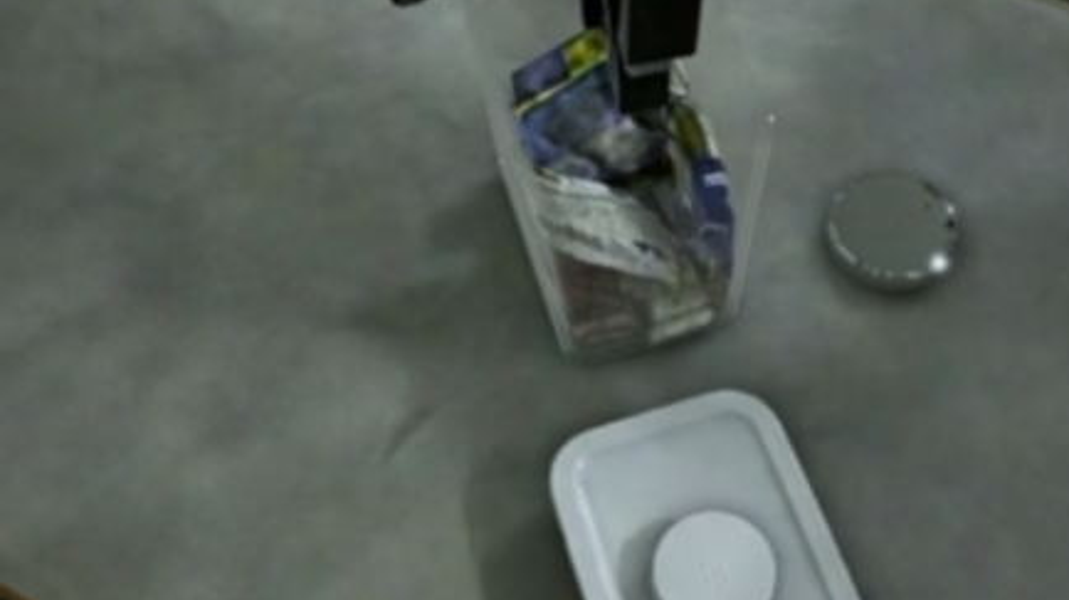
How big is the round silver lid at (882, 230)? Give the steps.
Actual span: about 6.4 cm
Edges: (827, 230), (957, 230)
Apparent span = 957 - 827 = 130 px
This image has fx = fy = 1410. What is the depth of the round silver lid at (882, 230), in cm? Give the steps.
Distance = focal length * actual span / apparent span = 1410 * 6.4 / 130 = 69.4 cm
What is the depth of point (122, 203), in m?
0.729
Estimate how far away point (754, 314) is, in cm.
68.9
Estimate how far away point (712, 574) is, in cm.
57.1
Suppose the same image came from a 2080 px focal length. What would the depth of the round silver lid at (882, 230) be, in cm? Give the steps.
Distance = focal length * actual span / apparent span = 2080 * 6.4 / 130 = 102.4 cm
